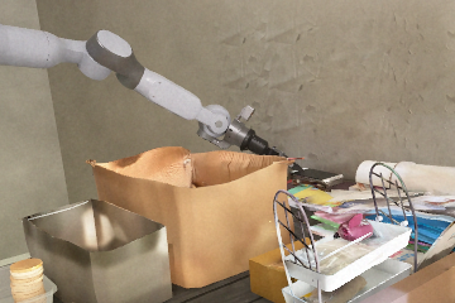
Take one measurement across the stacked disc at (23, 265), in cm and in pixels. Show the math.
Physical span ~ 5.0 cm
Endpoints: (10, 265), (41, 265)
Span in pixels = 41 - 10 = 31 px
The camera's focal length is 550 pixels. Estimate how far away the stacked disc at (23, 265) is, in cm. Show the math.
Depth = focal length * physical span / span in pixels = 550 * 5.0 / 31 = 88.7 cm
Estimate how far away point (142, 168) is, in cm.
126.3
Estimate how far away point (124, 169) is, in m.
1.23
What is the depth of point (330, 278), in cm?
72.7
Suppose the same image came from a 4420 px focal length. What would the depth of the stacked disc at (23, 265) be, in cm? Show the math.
Depth = focal length * physical span / span in pixels = 4420 * 5.0 / 31 = 712.9 cm
